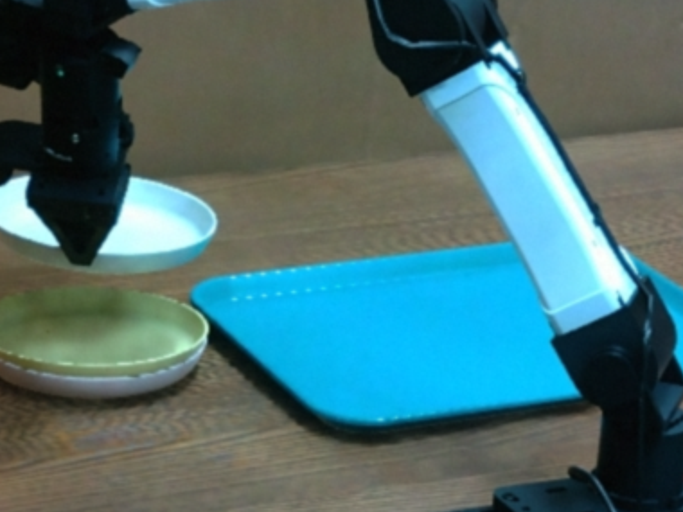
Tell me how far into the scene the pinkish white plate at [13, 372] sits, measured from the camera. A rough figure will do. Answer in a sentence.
The pinkish white plate at [13, 372] sits 2.1 m from the camera.

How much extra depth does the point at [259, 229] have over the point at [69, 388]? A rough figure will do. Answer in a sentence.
The distance from the camera to the point at [259, 229] exceeds that to the point at [69, 388] by 0.4 m.

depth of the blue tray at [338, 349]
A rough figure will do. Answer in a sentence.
The picture puts the blue tray at [338, 349] at a depth of 2.3 m.

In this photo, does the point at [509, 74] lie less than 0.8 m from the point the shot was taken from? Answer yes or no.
no

